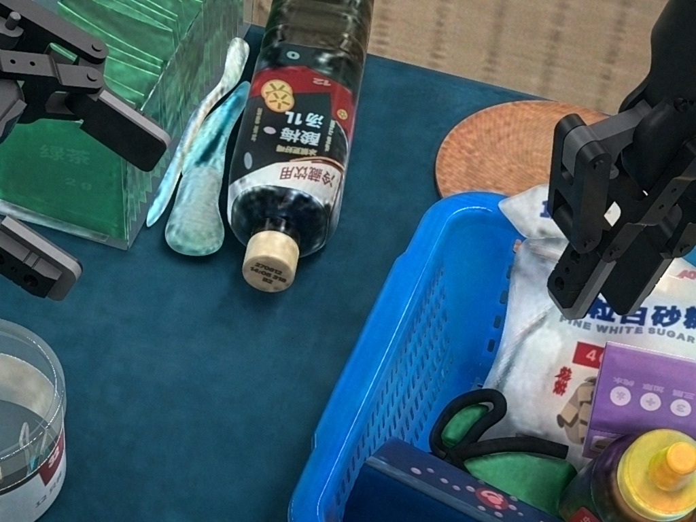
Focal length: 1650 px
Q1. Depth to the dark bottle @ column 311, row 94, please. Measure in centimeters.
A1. ~101.1 centimetres

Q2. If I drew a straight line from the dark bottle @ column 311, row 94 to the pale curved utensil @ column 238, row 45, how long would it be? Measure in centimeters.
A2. ~13.0 centimetres

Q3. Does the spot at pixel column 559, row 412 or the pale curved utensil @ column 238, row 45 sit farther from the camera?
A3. the pale curved utensil @ column 238, row 45

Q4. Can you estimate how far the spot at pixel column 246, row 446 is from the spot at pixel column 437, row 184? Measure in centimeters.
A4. ~24.5 centimetres

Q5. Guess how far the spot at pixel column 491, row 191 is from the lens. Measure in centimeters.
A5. ~105.7 centimetres

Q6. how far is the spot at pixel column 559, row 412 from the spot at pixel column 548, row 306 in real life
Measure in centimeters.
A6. ~5.8 centimetres

